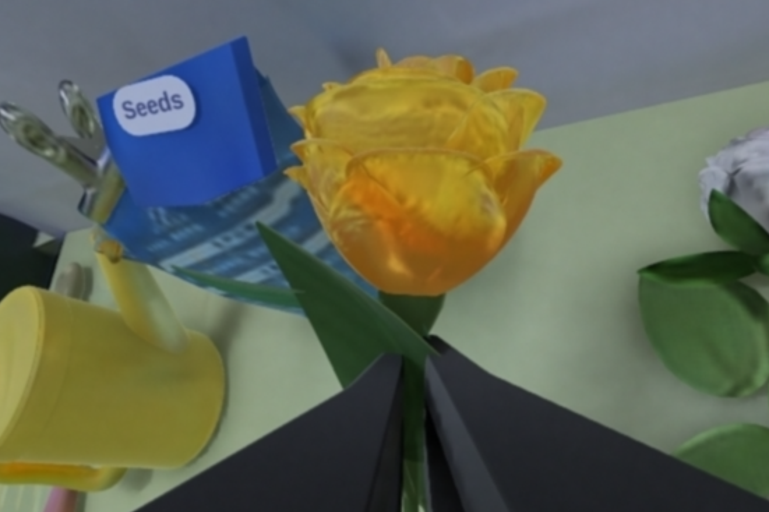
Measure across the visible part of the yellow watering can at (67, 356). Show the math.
Actual span ≈ 12.5 cm
Opposite edges: (32, 286), (126, 472)
Span in pixels = √((126 - 32)² + (472 - 286)²) = 208 px
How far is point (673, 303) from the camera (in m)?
0.194
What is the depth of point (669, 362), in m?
0.191
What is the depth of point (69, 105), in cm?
19.7
